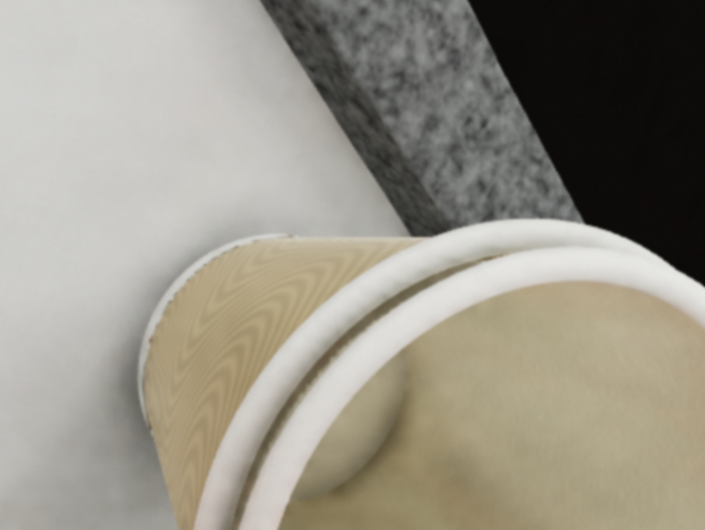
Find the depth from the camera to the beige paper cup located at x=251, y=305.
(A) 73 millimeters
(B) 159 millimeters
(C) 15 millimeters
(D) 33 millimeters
B
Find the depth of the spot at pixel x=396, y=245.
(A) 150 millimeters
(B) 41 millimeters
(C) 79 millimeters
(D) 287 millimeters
A
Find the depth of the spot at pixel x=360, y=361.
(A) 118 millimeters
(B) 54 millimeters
A
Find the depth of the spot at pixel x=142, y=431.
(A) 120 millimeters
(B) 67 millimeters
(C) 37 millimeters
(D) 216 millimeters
D
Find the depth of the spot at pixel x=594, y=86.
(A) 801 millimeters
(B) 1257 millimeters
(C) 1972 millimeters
B
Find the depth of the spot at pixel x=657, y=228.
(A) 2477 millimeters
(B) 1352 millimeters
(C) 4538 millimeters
B
